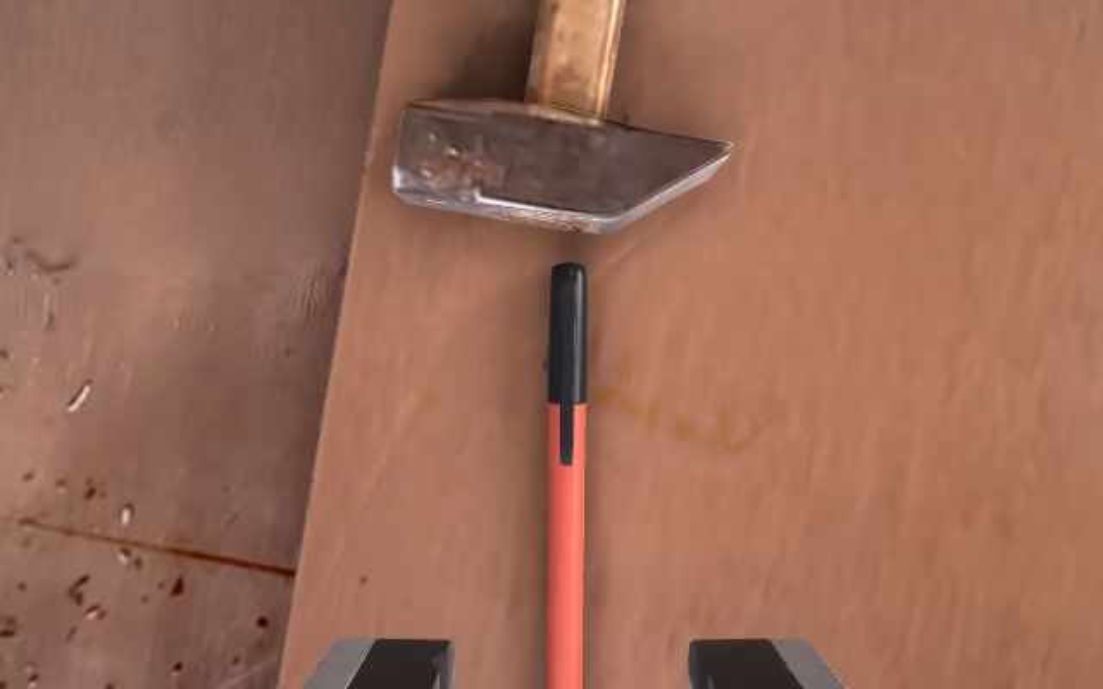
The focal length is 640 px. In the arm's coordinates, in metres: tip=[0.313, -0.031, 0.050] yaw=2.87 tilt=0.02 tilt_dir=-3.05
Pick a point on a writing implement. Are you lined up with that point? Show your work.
Writing implement: at (562, 536)
Where the gripper would land: (560, 522)
Gap right in the image: about 0.000 m
Gap up in the image: about -0.004 m
Image right, in the arm's axes = (cos(yaw), sin(yaw)) = (cos(2.87), sin(2.87)) = (-0.963, 0.268)
Image up, in the arm's axes = (-sin(yaw), cos(yaw)) = (-0.268, -0.963)
Move = gap right * image right + gap up * image up = 0.000 * (-0.963, 0.268) + (-0.004) * (-0.268, -0.963) = (0.001, 0.004) m
Goal = tip + move = (0.313, -0.031) + (0.001, 0.004) = (0.314, -0.027) m
Distance to move = sqrt(0.001^2 + 0.004^2) = 0.004 m
Lined up (within 0.02 m)? 0.004 < 0.02, so yes
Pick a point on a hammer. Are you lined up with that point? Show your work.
Hammer: at (483, 148)
Where the gripper would land: (560, 522)
Gap right in the image: about -0.019 m
Gap up in the image: about 0.090 m
Image right, in the arm's axes = (cos(yaw), sin(yaw)) = (cos(2.87), sin(2.87)) = (-0.963, 0.268)
Image up, in the arm's axes = (-sin(yaw), cos(yaw)) = (-0.268, -0.963)
Move = gap right * image right + gap up * image up = -0.019 * (-0.963, 0.268) + 0.090 * (-0.268, -0.963) = (-0.006, -0.092) m
Goal = tip + move = (0.313, -0.031) + (-0.006, -0.092) = (0.307, -0.123) m
Distance to move = sqrt((-0.006)^2 + (-0.092)^2) = 0.092 m
Lined up (within 0.02 m)? 0.092 >= 0.02, so no
